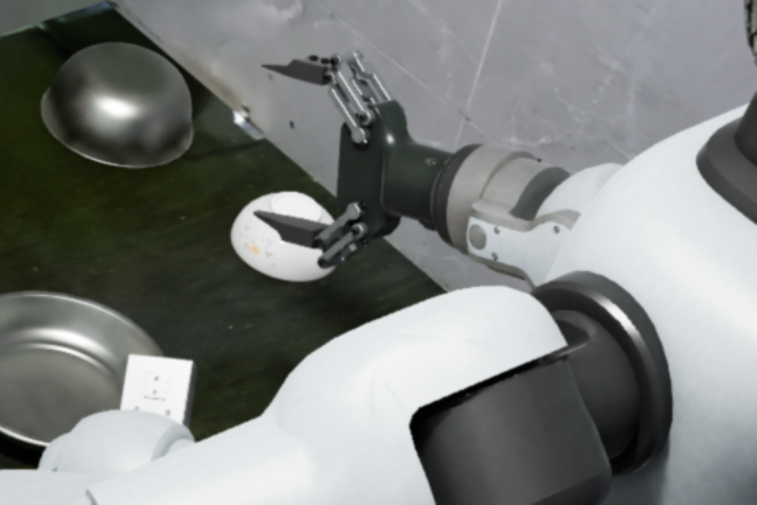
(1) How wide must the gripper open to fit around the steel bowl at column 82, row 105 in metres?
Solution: 0.12
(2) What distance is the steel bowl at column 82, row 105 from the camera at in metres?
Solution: 2.51
